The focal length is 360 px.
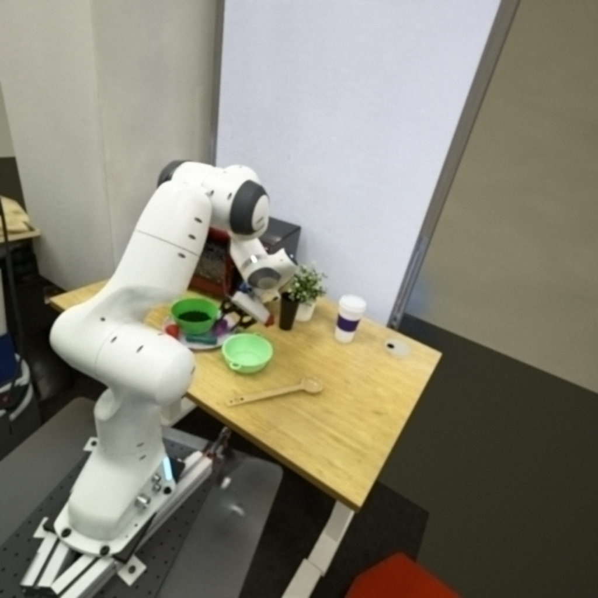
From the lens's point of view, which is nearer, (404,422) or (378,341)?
(404,422)

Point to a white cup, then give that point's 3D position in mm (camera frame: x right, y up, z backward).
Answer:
(344,330), at (167, -114, -1327)

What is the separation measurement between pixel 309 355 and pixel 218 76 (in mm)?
1231

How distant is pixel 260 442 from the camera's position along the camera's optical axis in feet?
3.075

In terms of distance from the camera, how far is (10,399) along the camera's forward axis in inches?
55.55

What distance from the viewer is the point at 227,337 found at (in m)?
1.260

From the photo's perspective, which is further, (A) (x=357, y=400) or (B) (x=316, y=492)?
(B) (x=316, y=492)

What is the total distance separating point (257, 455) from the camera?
1.806m

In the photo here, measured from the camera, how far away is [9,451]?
1455mm

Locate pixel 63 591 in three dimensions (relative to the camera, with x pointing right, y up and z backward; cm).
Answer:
(-38.9, -48.5, -60.3)

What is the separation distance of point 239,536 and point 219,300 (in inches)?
34.72

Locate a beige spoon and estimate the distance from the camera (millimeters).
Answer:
[311, 384], 1136 millimeters

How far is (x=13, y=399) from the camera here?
1.414m

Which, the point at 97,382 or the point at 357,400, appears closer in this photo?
the point at 357,400

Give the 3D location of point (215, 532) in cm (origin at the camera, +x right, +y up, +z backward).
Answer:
(-17.6, -48.9, -76.4)

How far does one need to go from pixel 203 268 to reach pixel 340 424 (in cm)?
77.8

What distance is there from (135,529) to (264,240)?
0.923 meters

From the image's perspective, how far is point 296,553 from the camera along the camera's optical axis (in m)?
1.458

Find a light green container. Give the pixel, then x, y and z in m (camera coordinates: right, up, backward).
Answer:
[235,348], at (-0.211, -0.163, -1.202)

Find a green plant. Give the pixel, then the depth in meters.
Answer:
[305, 306], 1.394 meters

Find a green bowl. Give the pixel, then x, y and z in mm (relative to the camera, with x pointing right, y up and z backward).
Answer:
(205, 325), at (-311, -89, -1217)

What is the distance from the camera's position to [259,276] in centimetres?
103.0
